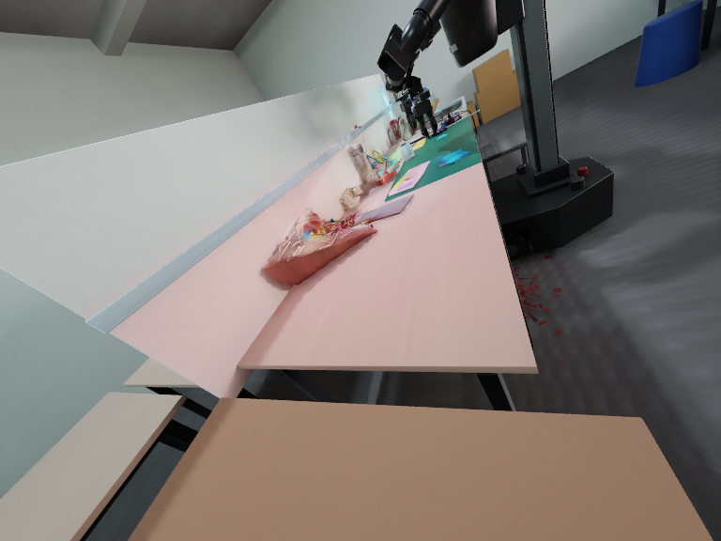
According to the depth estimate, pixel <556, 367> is 35.0 inches from the camera.
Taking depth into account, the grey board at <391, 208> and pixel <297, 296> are 19.5 inches apart.
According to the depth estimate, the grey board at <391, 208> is 36.3 inches from the camera.
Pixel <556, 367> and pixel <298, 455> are 39.7 inches apart.
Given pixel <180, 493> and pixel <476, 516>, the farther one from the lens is pixel <180, 493>.
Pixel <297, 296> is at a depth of 30.7 inches.
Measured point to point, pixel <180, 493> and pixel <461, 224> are 31.4 inches apart.
